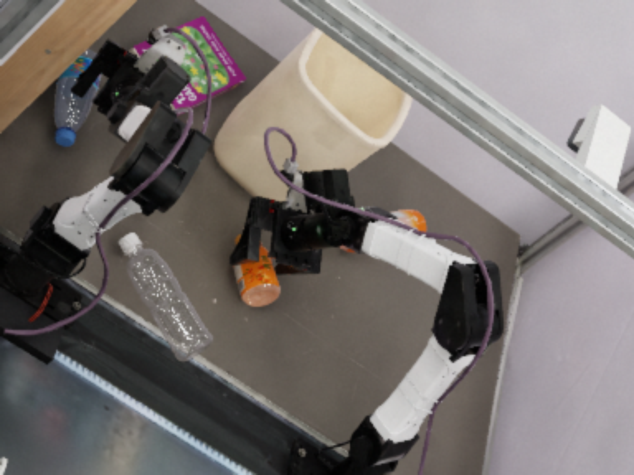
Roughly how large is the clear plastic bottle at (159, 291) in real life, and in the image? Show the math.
Physical span ≈ 20.0 cm
Edge pixels: (131, 245), (198, 354)
Apparent span = sqrt((198 - 131)^2 + (354 - 245)^2) = 128 px
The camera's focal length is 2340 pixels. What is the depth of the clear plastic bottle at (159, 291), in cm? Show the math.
Distance = focal length * physical span / apparent span = 2340 * 20.0 / 128 = 365.6 cm
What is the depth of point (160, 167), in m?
3.125
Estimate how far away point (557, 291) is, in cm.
419.9
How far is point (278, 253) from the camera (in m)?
3.676
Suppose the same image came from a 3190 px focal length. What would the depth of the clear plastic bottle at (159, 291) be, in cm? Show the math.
Distance = focal length * physical span / apparent span = 3190 * 20.0 / 128 = 498.4 cm
